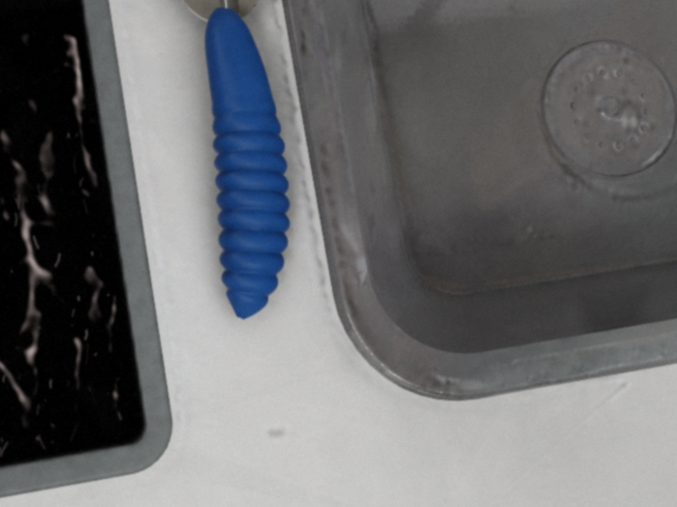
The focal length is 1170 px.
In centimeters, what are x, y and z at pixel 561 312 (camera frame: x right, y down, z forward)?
(7.0, 1.8, 37.2)

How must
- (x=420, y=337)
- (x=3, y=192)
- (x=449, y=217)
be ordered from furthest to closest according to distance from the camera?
(x=449, y=217) > (x=420, y=337) > (x=3, y=192)

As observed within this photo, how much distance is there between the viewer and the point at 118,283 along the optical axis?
1.073 ft

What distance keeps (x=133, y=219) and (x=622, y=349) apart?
0.15m

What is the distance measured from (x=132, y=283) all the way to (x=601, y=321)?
142 millimetres

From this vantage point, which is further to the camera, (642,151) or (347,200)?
(642,151)

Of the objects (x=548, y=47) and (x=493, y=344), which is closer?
(x=493, y=344)

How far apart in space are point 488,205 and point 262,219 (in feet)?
0.37

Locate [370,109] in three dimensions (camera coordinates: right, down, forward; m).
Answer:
(0.011, -0.048, 0.390)

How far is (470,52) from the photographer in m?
0.41

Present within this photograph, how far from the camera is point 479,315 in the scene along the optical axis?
1.236ft

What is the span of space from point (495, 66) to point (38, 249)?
0.18 metres

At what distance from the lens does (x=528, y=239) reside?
40.8 cm

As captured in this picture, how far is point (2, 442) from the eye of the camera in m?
0.32

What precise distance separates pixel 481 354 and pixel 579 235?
8.9 centimetres

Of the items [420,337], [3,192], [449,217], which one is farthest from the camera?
[449,217]

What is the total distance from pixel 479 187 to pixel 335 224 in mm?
86

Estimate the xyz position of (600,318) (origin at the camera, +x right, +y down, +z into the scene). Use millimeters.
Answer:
(80, 20, 362)

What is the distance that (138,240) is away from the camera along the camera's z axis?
1.088 ft

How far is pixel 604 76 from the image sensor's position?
0.42 meters

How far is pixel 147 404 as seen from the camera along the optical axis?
0.33m

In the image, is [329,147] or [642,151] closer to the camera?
[329,147]

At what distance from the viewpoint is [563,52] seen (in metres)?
0.42
